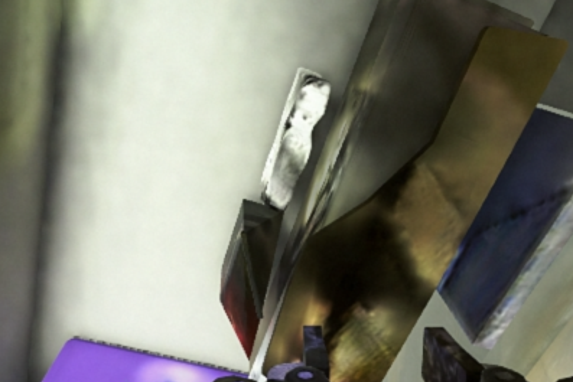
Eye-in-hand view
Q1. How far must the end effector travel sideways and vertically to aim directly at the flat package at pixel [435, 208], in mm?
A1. Right: 55 mm / up: 44 mm.

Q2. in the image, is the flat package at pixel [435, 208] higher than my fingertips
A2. Yes.

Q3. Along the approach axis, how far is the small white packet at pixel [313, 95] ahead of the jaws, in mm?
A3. 136 mm.

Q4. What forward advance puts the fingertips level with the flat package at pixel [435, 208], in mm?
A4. 98 mm.

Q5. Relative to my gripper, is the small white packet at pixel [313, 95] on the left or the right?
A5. Left.

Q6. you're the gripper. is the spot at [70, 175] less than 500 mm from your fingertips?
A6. Yes.

